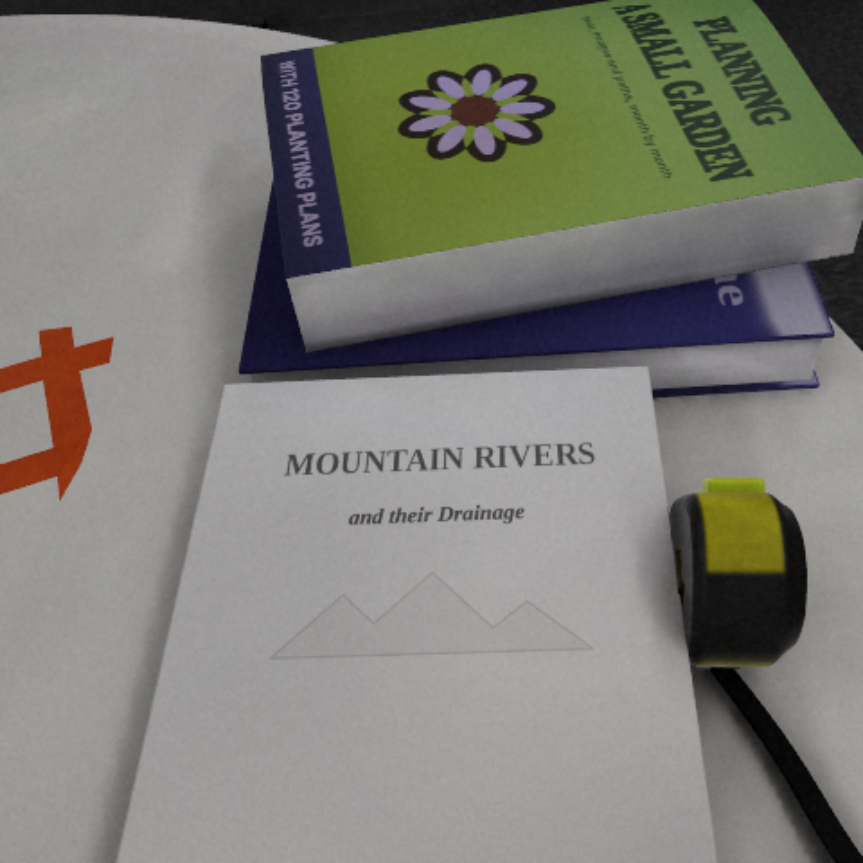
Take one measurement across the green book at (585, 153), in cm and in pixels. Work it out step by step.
Real size ≈ 25.3 cm
Edges: (276, 205), (832, 112)
Size in the image = √((832 - 276)² + (205 - 112)²) = 564 px
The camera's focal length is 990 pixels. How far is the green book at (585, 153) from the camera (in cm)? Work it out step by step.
Depth = focal length × real size / size in the image = 990 × 25.3 / 564 = 44.4 cm
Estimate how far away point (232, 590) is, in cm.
35.8
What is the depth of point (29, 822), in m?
0.348
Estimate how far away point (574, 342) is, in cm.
43.1
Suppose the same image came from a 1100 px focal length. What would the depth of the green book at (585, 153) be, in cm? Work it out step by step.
Depth = focal length × real size / size in the image = 1100 × 25.3 / 564 = 49.3 cm
